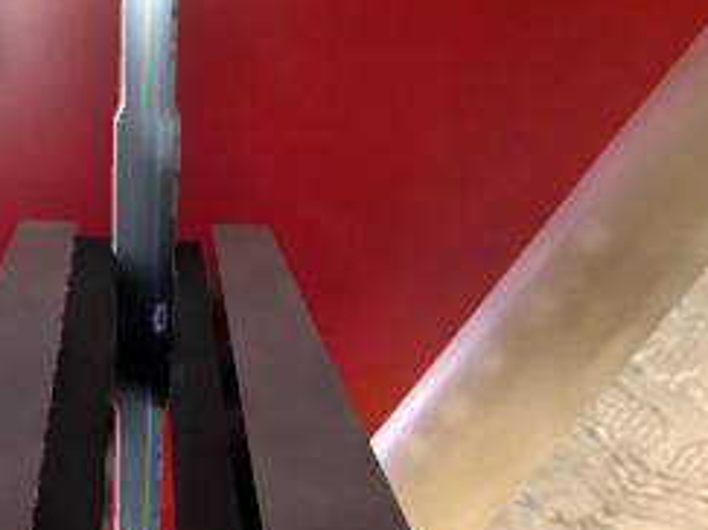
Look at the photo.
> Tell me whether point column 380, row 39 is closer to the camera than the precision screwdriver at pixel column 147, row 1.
no
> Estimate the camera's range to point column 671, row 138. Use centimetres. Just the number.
11.7
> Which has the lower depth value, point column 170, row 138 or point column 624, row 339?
point column 170, row 138
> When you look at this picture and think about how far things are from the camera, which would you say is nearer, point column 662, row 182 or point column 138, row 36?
point column 138, row 36
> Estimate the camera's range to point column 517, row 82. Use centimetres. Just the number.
11.2
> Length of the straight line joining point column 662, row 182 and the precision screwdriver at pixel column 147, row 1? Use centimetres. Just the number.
6.5
